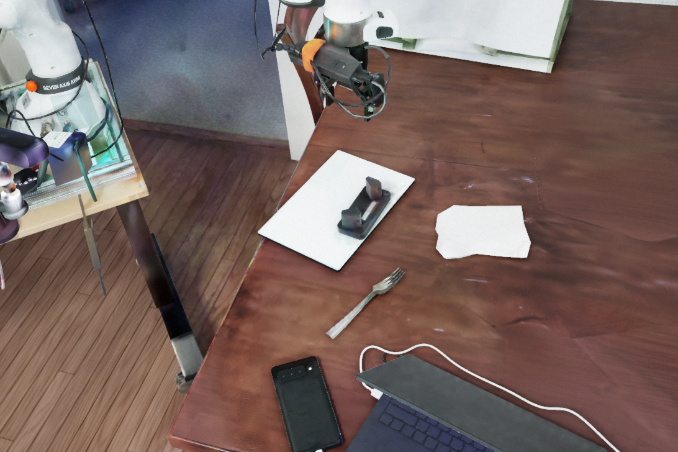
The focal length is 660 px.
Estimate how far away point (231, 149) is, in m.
2.771
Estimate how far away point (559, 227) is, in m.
1.299
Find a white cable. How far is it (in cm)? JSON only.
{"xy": [551, 408], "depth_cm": 101.0}
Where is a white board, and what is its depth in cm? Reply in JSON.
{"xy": [366, 192], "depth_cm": 138.6}
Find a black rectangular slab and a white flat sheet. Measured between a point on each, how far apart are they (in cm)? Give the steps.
Black rectangular slab: at (310, 415), depth ≈ 105.7 cm
White flat sheet: at (473, 225), depth ≈ 131.7 cm
Difference across the image ≈ 44.6 cm
Depth difference = 131.7 − 105.7 = 26.0 cm
Distance = √(difference across the image² + depth difference²) = √(44.6² + 26.0²) = 51.6 cm
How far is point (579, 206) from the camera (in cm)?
133.2
